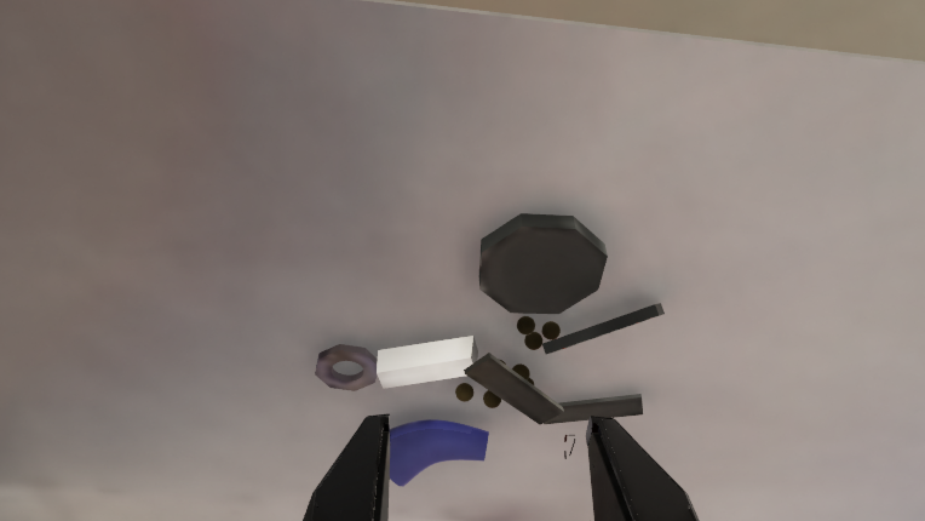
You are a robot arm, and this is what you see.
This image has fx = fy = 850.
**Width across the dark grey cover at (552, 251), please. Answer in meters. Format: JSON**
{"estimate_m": 0.021}

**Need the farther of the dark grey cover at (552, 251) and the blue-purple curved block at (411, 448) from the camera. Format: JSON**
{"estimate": "blue-purple curved block"}

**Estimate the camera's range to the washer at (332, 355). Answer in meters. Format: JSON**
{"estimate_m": 0.160}

